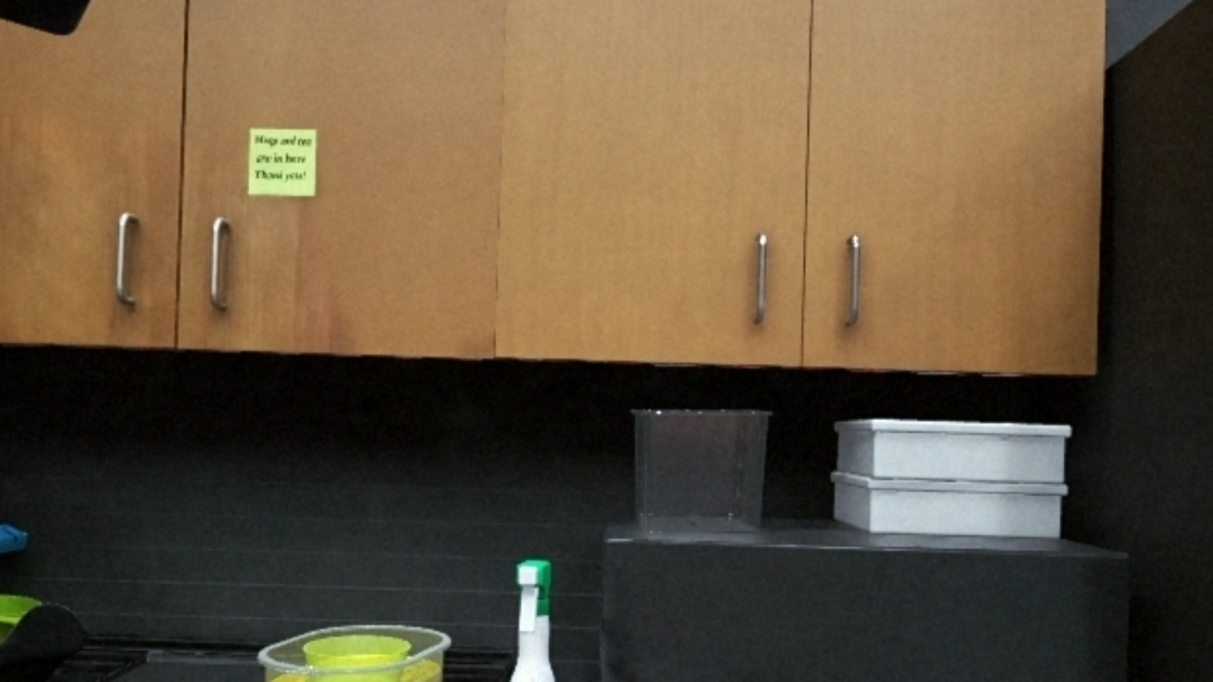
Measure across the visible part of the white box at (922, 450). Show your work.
Actual span: about 28.0 cm
Edges: (838, 448), (1063, 455)
Span in pixels = sqrt((1063 - 838)^2 + (455 - 448)^2) = 225 px
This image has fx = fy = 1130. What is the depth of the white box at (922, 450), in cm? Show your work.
Distance from the camera = focal length * actual span / span in pixels = 1130 * 28.0 / 225 = 140.6 cm
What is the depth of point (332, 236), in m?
1.306
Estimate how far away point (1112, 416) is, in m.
1.322
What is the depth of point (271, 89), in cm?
130.7
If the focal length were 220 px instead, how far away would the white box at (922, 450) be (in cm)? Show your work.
Distance from the camera = focal length * actual span / span in pixels = 220 * 28.0 / 225 = 27.4 cm
